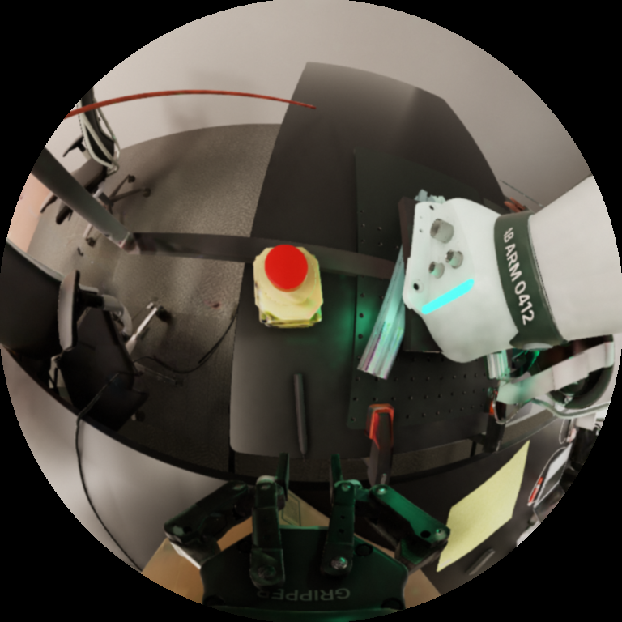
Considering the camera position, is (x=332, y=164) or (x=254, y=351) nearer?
(x=254, y=351)

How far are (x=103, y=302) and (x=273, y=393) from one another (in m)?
0.676

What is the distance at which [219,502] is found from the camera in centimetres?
7.4

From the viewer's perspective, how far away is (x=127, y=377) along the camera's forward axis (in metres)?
0.518

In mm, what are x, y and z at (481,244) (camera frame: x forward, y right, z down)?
(142, 150, -59)

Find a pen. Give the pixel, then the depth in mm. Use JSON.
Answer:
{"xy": [300, 421], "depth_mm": 227}

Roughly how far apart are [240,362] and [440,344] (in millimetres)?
233

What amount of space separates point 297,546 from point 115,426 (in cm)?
90.3

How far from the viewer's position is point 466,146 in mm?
396

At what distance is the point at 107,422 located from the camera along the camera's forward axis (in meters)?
0.471

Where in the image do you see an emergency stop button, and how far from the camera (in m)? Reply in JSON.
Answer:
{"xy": [274, 270], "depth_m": 0.172}

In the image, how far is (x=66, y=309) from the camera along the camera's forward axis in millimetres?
314

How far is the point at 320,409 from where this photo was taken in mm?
241

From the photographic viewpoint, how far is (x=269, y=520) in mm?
61

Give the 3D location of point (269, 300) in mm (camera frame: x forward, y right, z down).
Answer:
(194, -38, -10)

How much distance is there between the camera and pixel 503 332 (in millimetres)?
133

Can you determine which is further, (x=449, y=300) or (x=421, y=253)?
(x=421, y=253)

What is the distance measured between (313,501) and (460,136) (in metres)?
1.000

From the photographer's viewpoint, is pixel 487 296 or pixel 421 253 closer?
pixel 487 296
